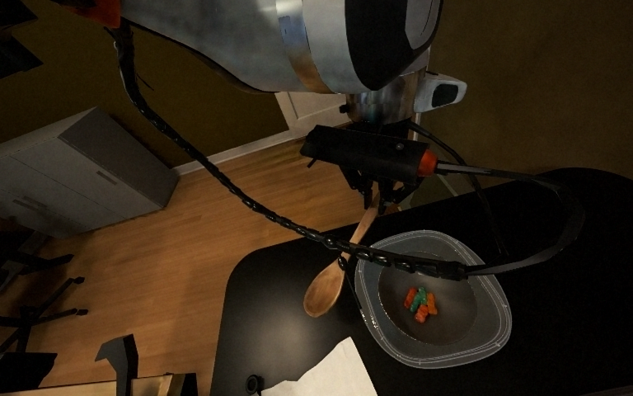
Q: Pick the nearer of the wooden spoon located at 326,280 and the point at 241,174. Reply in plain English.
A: The wooden spoon located at 326,280 sits closer.
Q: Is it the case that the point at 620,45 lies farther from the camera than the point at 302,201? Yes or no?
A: no
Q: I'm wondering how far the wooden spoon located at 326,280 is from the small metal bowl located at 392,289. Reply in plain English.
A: ~114 mm
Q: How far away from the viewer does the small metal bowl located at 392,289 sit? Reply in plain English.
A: 331 mm or so.
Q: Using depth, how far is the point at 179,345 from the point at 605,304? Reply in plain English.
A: It's about 1576 mm.
